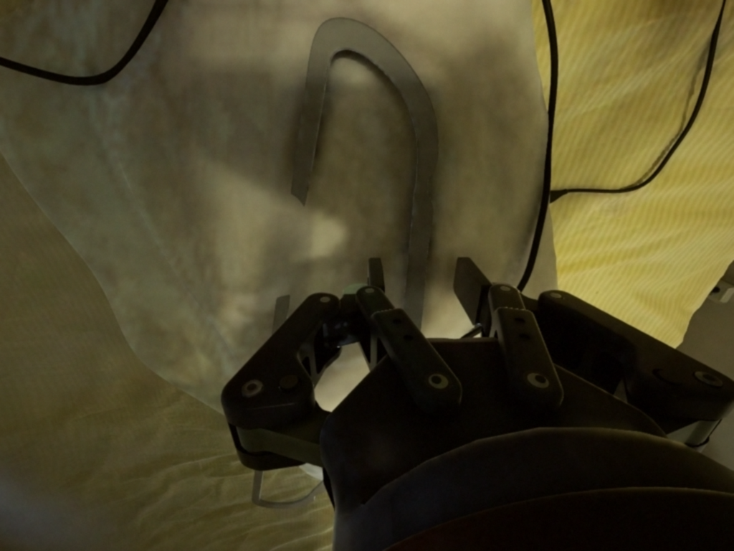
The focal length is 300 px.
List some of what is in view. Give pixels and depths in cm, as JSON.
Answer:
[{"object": "grey clothes hanger", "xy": [420, 103], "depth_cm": 13.4}, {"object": "black cable", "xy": [528, 271], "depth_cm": 19.2}]

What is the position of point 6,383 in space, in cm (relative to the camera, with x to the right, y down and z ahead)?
(-55.4, 16.6, 46.1)

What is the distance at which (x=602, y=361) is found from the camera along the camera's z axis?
0.109 m

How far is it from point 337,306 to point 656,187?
425mm

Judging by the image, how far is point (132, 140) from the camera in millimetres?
165

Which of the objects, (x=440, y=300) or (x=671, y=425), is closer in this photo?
(x=671, y=425)

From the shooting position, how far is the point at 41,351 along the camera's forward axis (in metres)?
0.431

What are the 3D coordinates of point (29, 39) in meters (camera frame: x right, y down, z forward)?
(-0.201, -0.140, 0.178)

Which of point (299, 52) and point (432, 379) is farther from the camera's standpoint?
point (299, 52)

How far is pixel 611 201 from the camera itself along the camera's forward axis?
0.345 meters

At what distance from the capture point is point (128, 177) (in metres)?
0.174

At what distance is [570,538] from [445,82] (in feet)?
0.562

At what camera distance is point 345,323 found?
0.121m

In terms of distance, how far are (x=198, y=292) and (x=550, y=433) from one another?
207mm

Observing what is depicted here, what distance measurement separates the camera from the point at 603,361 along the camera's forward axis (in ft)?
0.357

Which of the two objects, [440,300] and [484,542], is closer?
[484,542]

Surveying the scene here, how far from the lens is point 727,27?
0.265m

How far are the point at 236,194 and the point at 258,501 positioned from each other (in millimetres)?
352
